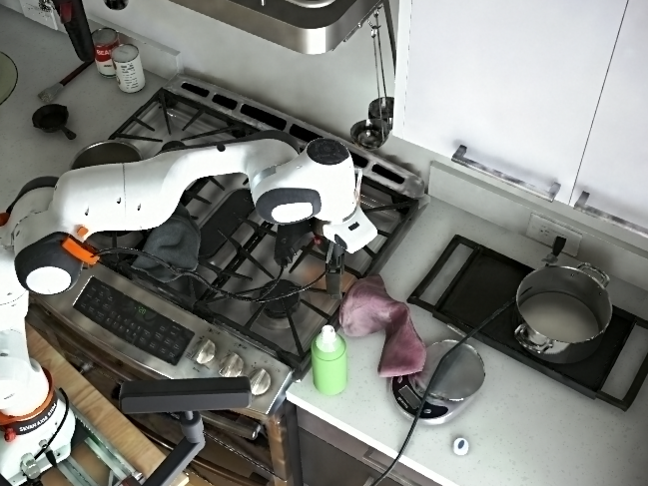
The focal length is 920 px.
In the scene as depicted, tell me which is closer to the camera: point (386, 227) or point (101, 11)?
point (386, 227)

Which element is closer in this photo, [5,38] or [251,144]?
[251,144]

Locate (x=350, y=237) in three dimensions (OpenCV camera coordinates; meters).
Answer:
(0.047, -0.010, 1.592)

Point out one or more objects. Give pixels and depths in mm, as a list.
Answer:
- steel pot (569,295): 2012 mm
- green soap bottle (325,368): 1808 mm

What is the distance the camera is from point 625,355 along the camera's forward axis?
194.6 cm

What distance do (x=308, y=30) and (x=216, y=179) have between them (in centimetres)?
98.7

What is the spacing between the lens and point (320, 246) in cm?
167.2

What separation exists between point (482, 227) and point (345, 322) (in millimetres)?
433

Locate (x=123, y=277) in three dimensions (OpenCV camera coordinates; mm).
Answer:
(-448, 78, 2057)

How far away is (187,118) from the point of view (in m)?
2.42

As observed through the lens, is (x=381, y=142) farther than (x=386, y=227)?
No

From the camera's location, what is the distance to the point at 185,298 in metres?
2.01

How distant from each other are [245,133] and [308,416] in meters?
0.75

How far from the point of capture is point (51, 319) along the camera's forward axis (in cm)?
219.5

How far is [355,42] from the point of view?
2.03 metres

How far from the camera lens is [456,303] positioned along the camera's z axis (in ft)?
6.61

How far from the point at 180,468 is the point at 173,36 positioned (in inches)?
55.15

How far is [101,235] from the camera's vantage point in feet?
7.22
